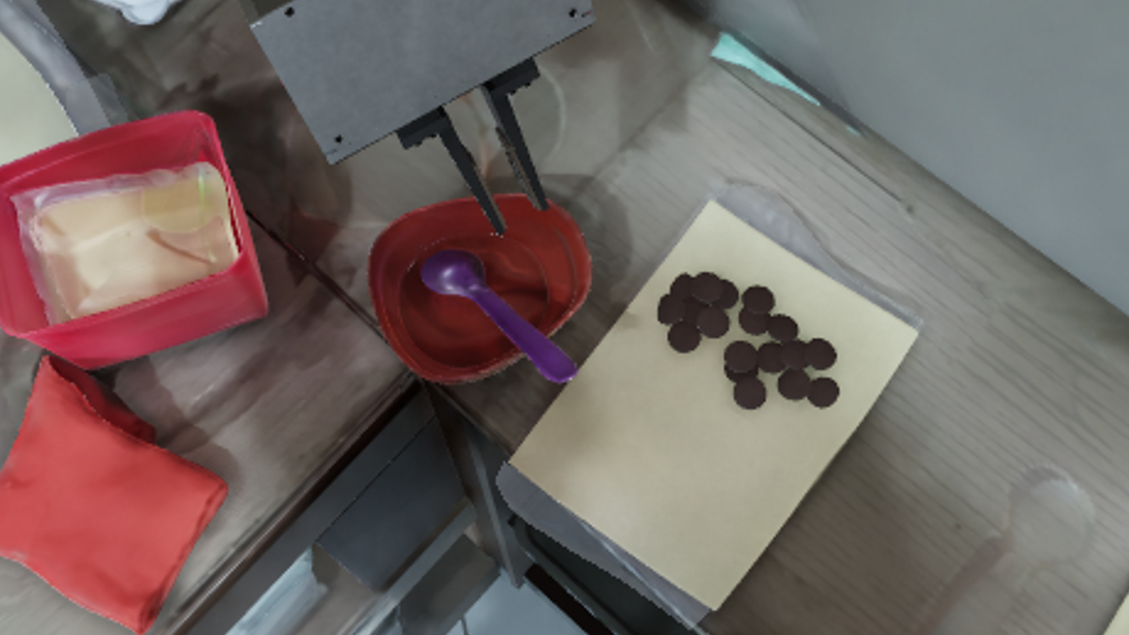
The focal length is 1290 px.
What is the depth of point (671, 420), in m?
0.840
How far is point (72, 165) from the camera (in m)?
0.824
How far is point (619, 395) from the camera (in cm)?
84.7
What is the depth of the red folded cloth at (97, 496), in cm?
84.3
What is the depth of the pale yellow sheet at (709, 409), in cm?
87.2
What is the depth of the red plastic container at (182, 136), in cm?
85.6
